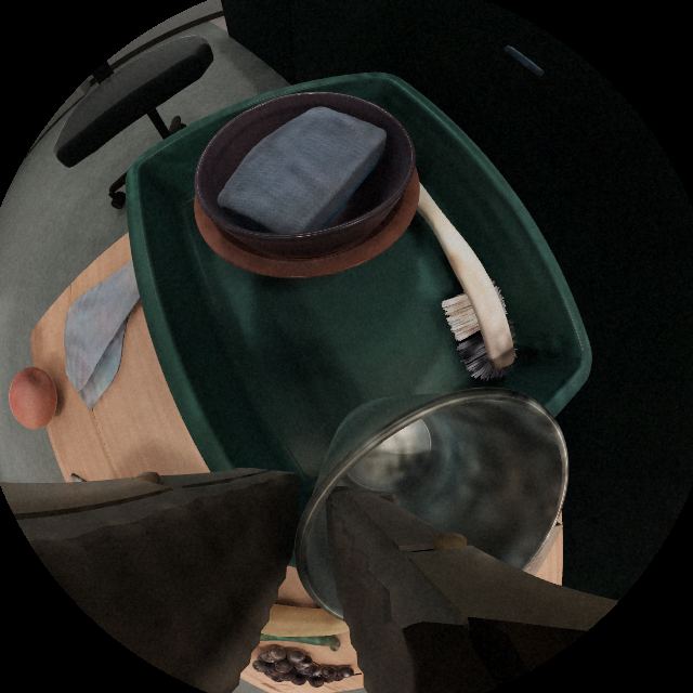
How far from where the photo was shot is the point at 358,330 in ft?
0.654

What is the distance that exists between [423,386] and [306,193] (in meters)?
0.164

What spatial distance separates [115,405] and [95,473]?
0.107 metres

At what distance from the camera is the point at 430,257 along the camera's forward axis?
0.209 m

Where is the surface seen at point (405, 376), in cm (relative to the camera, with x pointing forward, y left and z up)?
(19.9, -4.7, -2.4)

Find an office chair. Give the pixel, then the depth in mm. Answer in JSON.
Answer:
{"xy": [177, 122], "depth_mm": 546}

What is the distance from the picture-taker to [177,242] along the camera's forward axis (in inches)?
6.83

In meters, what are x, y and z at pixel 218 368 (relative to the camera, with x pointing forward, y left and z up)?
(0.160, 0.087, -0.015)

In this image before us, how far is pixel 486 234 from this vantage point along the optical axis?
0.180 meters

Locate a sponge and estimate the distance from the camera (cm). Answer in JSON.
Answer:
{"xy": [347, 147], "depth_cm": 13.3}

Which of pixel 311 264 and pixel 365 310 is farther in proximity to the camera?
pixel 365 310

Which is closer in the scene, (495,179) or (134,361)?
(495,179)

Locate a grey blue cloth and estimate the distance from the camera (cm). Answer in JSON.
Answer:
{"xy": [102, 348], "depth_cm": 17.6}

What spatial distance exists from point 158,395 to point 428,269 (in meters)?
0.266

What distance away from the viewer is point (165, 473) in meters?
0.180

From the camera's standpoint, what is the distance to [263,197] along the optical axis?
0.434 ft

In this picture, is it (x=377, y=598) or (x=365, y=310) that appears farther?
(x=365, y=310)

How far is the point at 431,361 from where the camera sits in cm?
20.1

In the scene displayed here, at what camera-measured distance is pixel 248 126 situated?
0.448 feet

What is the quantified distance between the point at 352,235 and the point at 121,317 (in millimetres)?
227
